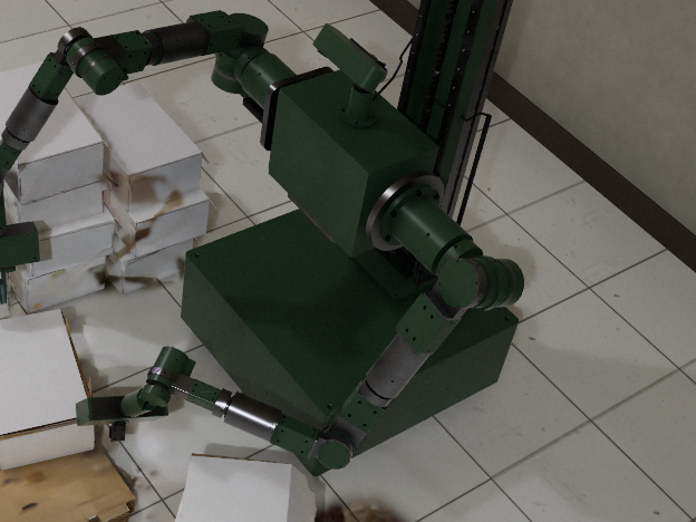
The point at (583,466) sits 2.64 m from the camera.
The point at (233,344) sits 2.53 m from the camera.
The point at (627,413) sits 2.77 m from the camera.
